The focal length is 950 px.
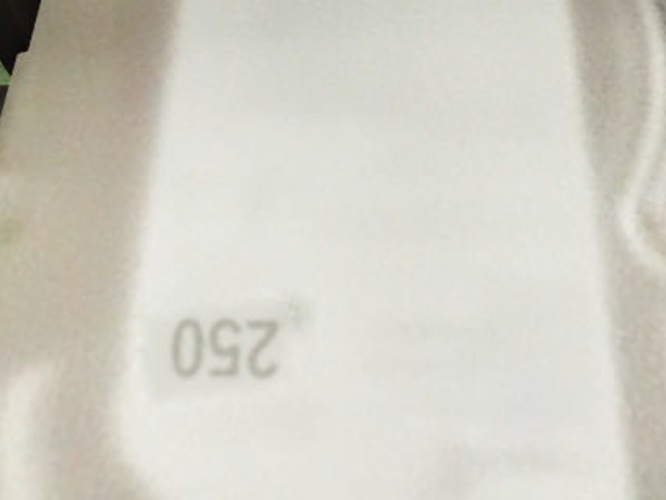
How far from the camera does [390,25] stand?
0.127 meters

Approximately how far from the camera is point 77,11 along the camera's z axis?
0.433 ft

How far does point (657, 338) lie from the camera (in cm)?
10.4

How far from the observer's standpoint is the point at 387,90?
12.2 cm

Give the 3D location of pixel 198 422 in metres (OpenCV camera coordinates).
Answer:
(-0.014, 0.018, 0.104)

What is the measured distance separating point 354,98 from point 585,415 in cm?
4.9

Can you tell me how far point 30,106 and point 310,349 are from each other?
0.050 metres

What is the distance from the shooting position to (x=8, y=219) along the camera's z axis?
0.386ft

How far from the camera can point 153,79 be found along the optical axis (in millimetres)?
126

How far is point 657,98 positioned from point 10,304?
0.271 ft

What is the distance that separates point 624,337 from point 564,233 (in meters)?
0.014

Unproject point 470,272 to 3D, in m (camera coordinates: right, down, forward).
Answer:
(0.016, 0.003, 0.110)

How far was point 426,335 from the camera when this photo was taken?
0.106m

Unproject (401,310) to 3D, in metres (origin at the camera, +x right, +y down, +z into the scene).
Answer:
(0.008, 0.007, 0.108)

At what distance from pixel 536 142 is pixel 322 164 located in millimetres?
27

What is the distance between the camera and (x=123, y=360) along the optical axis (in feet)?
0.354

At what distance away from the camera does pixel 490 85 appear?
0.399 ft
